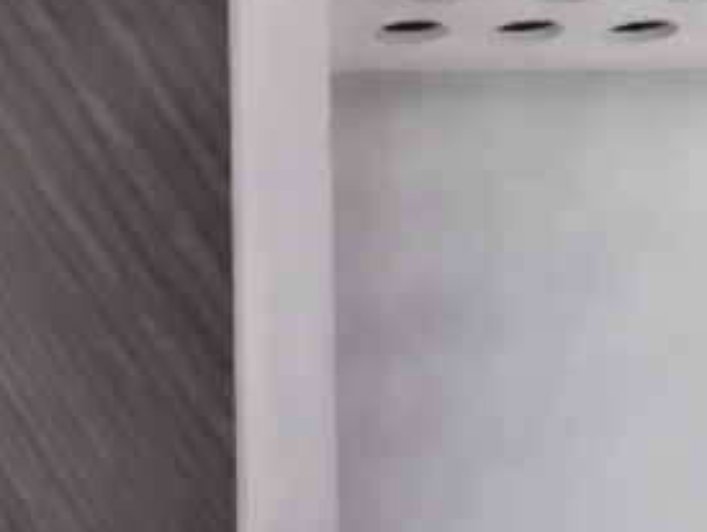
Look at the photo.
distance camera to the spot at pixel x=309, y=188 (centimetres) ... 7.1
the spot at pixel x=55, y=129 depth from viewpoint (centimetres) ... 14.9
the spot at pixel x=178, y=487 camera range (centimetres) ... 15.2
the spot at pixel x=659, y=502 z-depth (centimetres) ... 16.2
lens-to-spot at pixel x=93, y=109 distance (centimetres) ... 15.0
the spot at pixel x=543, y=314 depth (centimetres) ... 15.9
the spot at pixel x=158, y=286 depth (from camera) (centimetres) ... 15.2
